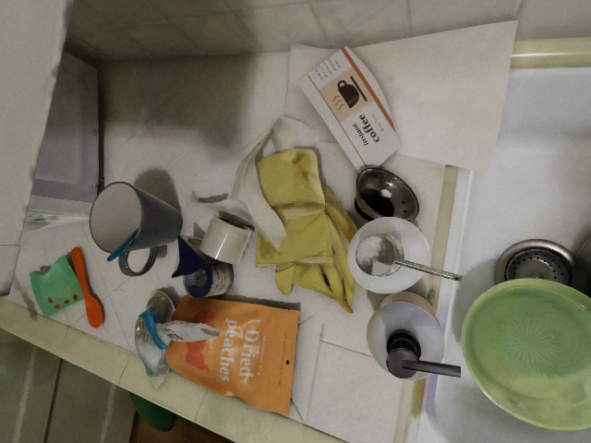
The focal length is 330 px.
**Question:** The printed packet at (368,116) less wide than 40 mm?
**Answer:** no

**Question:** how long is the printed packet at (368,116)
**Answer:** about 156 mm

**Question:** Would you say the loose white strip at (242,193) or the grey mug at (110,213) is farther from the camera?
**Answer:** the grey mug

